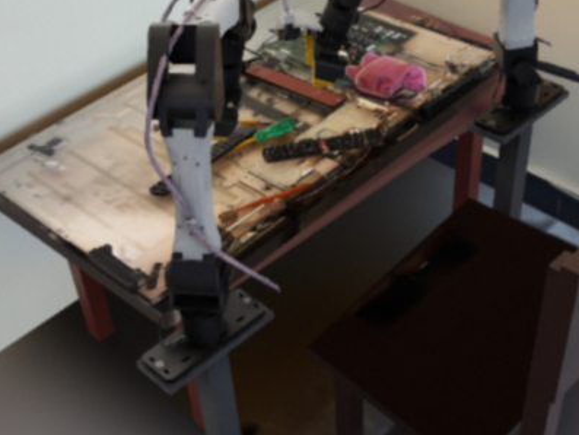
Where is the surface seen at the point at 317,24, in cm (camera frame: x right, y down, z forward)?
(4.7, -33.7, 161.8)

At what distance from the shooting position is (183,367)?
1.322 metres

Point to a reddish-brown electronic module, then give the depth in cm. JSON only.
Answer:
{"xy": [264, 72], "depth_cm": 195.5}

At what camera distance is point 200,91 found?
3.868 ft

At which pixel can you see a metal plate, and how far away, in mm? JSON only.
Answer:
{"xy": [333, 127], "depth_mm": 1796}

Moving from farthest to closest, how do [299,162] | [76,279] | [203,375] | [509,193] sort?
[76,279] → [509,193] → [299,162] → [203,375]

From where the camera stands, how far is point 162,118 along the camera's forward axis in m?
1.198

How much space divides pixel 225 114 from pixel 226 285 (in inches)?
12.27

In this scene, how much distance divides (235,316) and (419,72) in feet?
2.385

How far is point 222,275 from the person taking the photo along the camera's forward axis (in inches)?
51.17

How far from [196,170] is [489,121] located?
2.368 ft

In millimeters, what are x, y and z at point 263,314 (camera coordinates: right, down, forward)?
(-41, 149, 1403)

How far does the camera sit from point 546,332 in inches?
44.84

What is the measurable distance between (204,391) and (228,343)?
0.122 m

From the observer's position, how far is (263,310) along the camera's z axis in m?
1.402

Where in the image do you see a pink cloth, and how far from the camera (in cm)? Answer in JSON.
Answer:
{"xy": [404, 76], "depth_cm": 185.9}

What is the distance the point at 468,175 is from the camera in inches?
92.46

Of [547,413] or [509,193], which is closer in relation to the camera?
[547,413]

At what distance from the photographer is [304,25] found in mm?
1603

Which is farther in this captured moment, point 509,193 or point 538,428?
point 509,193
